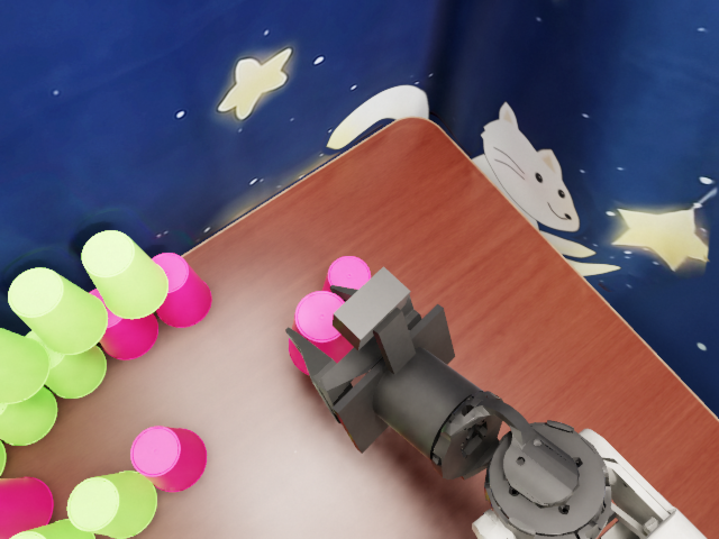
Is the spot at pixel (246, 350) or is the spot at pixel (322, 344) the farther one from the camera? spot at pixel (246, 350)
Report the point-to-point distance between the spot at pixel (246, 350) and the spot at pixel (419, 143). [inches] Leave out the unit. 12.9
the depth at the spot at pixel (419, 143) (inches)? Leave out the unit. 29.8
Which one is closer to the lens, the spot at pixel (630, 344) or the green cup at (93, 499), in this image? green cup at (93, 499)
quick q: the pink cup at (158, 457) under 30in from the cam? Yep
